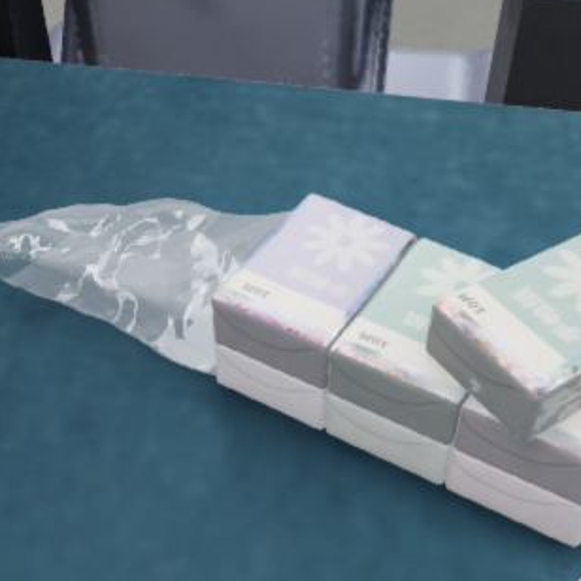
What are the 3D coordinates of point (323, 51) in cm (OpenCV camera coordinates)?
(2.2, -16.5, 77.0)

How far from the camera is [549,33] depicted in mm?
682

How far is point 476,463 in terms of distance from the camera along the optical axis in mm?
394

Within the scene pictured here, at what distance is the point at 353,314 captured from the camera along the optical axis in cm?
40.9

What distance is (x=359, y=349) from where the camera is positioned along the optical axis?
395 millimetres

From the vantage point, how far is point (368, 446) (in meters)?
0.42

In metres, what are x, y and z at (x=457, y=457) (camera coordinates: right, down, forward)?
(0.063, 0.063, 0.398)

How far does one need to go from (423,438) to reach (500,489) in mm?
34

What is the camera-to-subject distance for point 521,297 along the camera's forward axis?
0.38m

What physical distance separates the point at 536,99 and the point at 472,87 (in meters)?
0.49

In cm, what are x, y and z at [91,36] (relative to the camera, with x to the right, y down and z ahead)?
(-14.4, -18.1, 78.4)

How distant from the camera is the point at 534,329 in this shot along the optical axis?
0.37 metres

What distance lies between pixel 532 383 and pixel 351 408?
0.09 metres

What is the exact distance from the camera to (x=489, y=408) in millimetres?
372

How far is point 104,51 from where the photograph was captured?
789mm

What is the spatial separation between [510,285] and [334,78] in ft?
1.43
